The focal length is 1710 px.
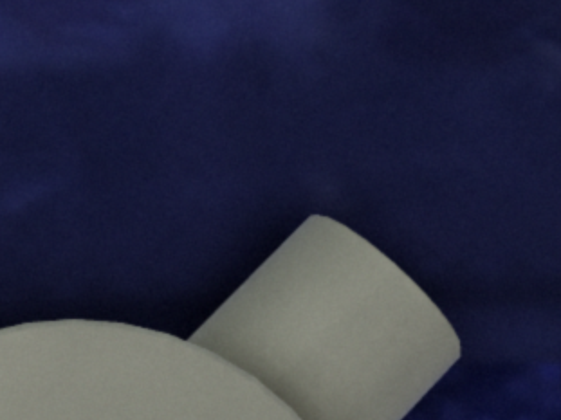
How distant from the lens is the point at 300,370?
195 millimetres

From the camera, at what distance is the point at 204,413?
0.184 metres

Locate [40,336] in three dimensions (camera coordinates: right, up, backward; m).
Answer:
(-0.026, -0.014, -0.182)

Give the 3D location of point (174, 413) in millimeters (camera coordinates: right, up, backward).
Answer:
(-11, -22, -183)

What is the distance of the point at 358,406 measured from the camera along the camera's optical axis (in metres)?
0.198

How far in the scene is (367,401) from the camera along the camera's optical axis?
0.650 feet

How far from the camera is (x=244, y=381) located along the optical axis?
185 mm

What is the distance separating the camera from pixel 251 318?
0.199 meters

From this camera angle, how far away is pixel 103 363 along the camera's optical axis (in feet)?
0.600

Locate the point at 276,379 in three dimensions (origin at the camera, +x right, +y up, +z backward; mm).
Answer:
(0, -19, -195)

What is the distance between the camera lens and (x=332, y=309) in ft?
0.647

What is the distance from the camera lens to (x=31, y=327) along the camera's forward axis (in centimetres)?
18.2
